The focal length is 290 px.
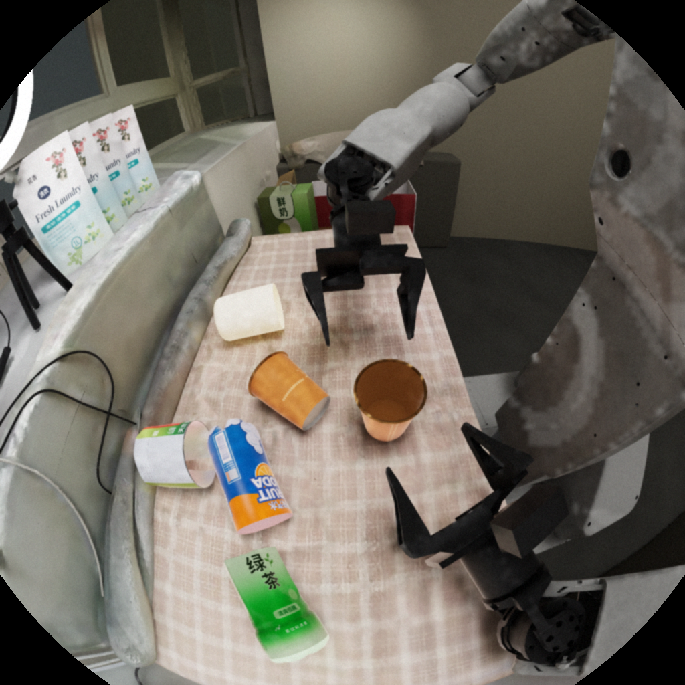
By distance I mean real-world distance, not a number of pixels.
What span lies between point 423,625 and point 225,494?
10.25 inches

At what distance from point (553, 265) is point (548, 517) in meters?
1.841

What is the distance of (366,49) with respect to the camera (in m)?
0.772

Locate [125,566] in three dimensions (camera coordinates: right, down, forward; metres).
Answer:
(-0.251, 0.259, 0.187)

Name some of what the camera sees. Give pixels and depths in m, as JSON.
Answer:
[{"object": "refill pouch", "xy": [71, 211], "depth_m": 0.274}, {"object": "green tea bottle", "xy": [300, 629], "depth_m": 0.158}, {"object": "orange paper cup", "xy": [300, 403], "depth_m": 0.314}]

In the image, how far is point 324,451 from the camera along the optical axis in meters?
0.332

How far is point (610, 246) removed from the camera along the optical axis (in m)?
0.178

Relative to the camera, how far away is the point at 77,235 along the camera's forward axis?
299 mm

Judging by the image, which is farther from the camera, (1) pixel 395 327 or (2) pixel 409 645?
(1) pixel 395 327

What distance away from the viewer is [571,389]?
0.280 metres

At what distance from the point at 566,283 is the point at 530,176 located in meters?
0.658

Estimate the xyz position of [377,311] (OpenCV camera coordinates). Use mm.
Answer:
(58, -51, 464)

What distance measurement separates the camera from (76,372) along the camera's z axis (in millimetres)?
228

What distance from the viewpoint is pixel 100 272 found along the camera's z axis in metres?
0.278

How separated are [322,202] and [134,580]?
3.903ft

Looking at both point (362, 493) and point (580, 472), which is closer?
point (362, 493)

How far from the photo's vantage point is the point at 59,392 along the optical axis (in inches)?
7.60

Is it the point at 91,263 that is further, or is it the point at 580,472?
the point at 580,472
